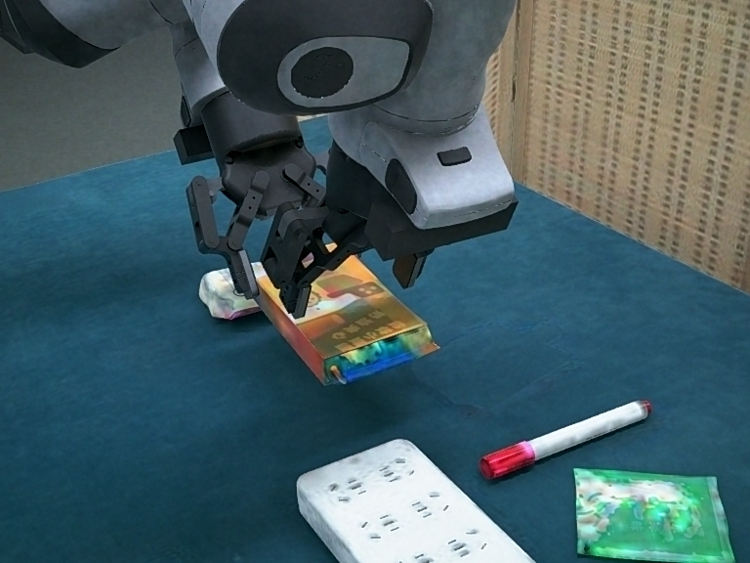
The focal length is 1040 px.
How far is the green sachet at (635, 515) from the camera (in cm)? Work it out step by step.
True size ≈ 9.9 cm
Edges: (576, 512), (727, 521)
Size in the image = sqrt((727 - 576)^2 + (521 - 512)^2) = 151 px
Depth = focal length * true size / size in the image = 1040 * 9.9 / 151 = 68.2 cm
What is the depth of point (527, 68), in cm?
159.3
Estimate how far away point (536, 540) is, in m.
0.68
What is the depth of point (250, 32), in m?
0.50
